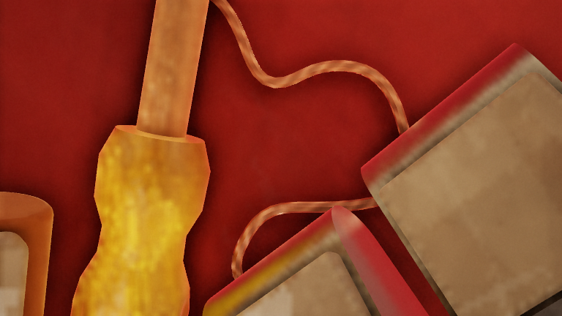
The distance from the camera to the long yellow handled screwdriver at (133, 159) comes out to 78 mm.
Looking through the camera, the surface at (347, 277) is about 69 mm away.
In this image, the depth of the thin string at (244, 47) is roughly 92 mm.
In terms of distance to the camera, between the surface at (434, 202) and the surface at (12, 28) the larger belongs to the surface at (12, 28).
